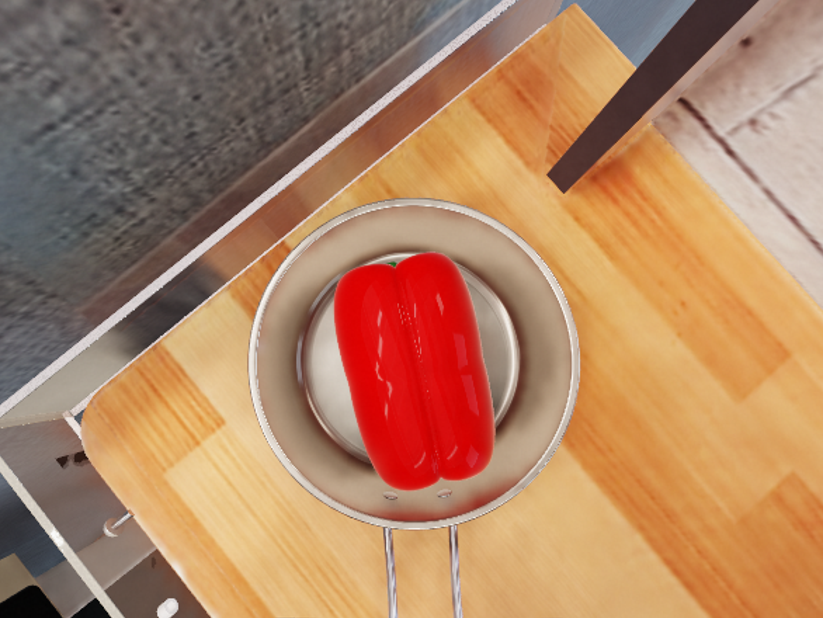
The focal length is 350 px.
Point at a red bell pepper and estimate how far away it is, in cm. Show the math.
Pixel: (429, 440)
Edge pixels: (392, 261), (439, 481)
Apparent size = sqrt((439 - 392)**2 + (481 - 261)**2) = 225 px
Actual size ~ 6.4 cm
Depth = focal length * actual size / apparent size = 350 * 6.4 / 225 = 10.0 cm
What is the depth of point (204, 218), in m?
0.141
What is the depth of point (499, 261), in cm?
12.4
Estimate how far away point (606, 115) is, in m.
0.107
